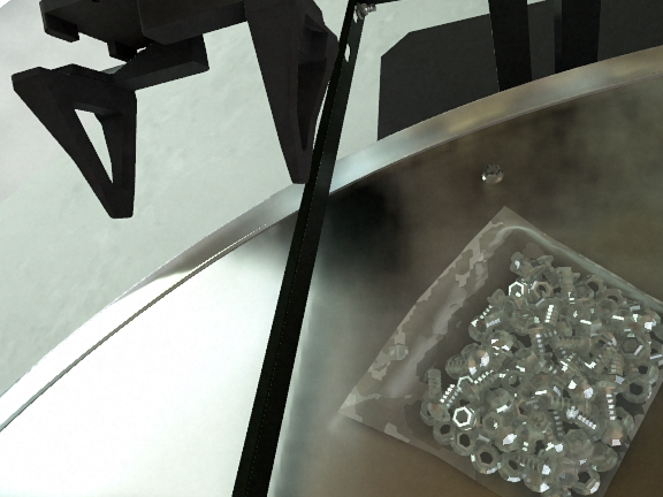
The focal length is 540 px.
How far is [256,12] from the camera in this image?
224 mm

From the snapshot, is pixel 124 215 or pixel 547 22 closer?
pixel 124 215

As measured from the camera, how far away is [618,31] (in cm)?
95.9

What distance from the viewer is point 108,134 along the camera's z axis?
0.310m

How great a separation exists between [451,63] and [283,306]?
93.3 centimetres

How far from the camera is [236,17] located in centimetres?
24.2

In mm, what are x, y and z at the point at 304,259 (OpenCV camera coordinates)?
(-14, 6, 286)

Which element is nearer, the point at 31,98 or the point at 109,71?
the point at 31,98

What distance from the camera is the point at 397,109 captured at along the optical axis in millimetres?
1044

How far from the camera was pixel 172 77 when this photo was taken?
0.310 m

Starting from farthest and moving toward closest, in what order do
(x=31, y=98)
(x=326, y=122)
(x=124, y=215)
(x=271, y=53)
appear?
(x=326, y=122), (x=124, y=215), (x=31, y=98), (x=271, y=53)

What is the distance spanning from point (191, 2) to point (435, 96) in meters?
0.856

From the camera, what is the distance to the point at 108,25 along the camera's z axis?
0.282 m

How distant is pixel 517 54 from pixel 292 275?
67.2 centimetres

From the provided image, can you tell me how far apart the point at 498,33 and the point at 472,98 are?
9.11 inches

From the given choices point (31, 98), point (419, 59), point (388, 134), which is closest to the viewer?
point (31, 98)

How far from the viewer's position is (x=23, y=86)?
0.265 meters

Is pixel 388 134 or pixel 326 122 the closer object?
pixel 326 122

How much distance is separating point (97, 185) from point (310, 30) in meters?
0.131

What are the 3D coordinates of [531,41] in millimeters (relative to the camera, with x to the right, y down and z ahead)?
(382, -395, 1020)

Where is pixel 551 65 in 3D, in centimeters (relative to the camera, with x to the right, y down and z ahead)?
(40.2, -33.4, 97.1)

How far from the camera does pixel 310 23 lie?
0.811 feet
